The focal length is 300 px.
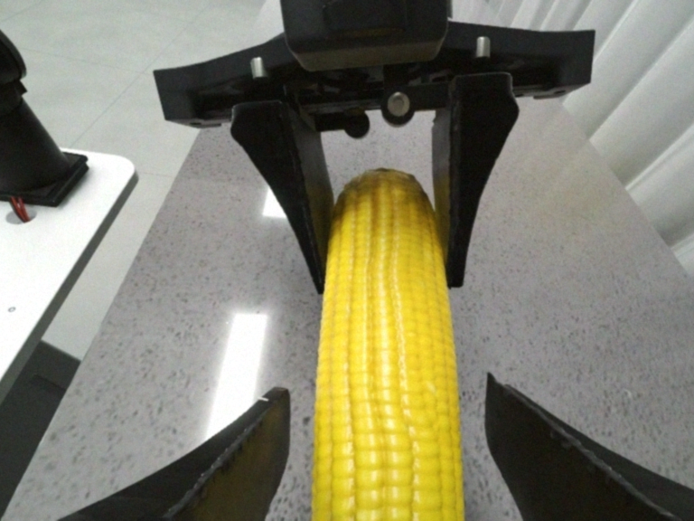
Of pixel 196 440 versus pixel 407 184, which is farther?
pixel 196 440

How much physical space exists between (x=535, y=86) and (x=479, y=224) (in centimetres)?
23.4

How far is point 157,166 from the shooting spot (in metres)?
1.476

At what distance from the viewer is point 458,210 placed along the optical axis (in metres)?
0.100

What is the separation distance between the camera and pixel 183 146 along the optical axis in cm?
157.8

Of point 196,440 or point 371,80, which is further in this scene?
point 196,440

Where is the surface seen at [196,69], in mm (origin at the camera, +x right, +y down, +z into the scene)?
(-47, -62, 104)

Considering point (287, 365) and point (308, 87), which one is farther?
point (287, 365)

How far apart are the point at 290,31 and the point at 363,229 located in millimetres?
57

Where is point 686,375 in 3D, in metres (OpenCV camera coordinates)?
(0.313, 0.106, 0.237)

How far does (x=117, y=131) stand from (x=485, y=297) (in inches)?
74.26

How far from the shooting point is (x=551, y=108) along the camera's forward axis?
0.522m

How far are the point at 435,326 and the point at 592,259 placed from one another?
33.9 centimetres

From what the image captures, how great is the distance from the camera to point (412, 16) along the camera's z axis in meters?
0.070

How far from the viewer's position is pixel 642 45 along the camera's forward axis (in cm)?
43.8

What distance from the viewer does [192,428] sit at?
0.188 meters

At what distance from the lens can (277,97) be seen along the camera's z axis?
107mm
